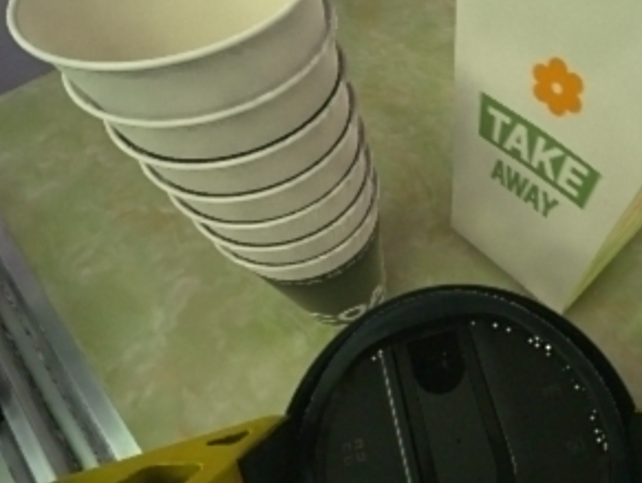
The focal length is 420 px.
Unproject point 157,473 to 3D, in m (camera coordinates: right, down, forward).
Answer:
(-0.023, 0.039, 0.079)

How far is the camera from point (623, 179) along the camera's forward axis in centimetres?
14.1

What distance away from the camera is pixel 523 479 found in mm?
72

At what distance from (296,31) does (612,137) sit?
0.119m

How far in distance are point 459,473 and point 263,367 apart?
0.777 feet

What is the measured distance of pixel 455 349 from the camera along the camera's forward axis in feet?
0.305

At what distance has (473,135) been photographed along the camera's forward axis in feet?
0.721

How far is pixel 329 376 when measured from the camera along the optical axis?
3.77 inches

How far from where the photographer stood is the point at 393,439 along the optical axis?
8.5 cm

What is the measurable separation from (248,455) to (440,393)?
1.56 inches

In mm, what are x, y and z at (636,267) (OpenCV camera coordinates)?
(236, 19, 249)

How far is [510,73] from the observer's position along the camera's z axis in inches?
6.70

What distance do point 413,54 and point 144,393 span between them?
1.287ft

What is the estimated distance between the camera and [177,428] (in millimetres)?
300
